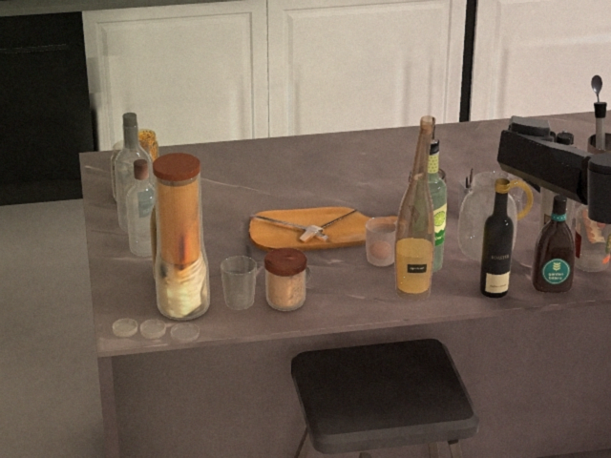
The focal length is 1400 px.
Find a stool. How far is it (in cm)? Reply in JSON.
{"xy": [431, 399], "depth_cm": 333.8}
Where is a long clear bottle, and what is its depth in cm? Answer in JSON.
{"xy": [419, 252], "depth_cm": 294.4}
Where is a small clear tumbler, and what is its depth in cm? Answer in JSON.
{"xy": [236, 275], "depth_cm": 292.8}
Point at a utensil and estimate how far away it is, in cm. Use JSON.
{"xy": [314, 232], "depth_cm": 320.4}
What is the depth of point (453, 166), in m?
3.545
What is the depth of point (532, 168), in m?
2.719
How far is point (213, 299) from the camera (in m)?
3.020
